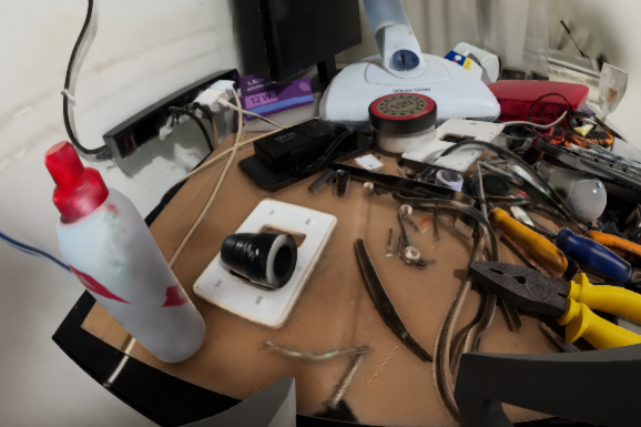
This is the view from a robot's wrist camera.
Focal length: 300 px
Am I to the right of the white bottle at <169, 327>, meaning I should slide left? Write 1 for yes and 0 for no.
1
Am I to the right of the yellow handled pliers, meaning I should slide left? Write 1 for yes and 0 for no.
0
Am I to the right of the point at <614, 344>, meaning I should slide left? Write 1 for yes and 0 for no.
0
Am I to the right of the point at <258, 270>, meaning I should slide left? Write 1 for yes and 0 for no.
1
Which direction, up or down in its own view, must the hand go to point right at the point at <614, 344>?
down
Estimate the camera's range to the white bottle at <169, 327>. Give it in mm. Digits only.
145
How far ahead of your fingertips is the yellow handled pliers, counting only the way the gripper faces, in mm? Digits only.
83
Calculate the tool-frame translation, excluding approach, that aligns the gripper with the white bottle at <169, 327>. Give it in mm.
left by 100 / down by 22
